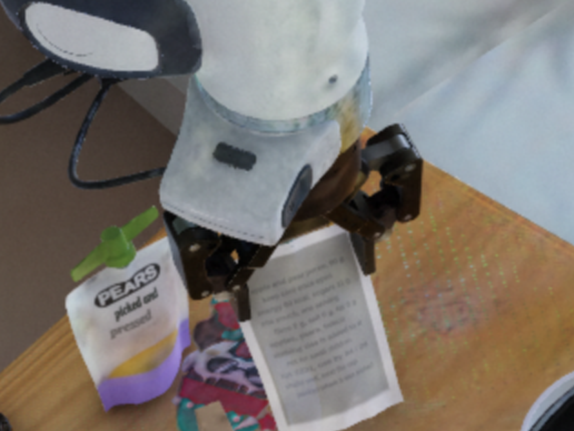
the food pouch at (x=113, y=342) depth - 4.9 ft.
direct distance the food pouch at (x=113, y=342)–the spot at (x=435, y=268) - 0.7 ft.
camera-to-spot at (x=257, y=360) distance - 4.8 ft.
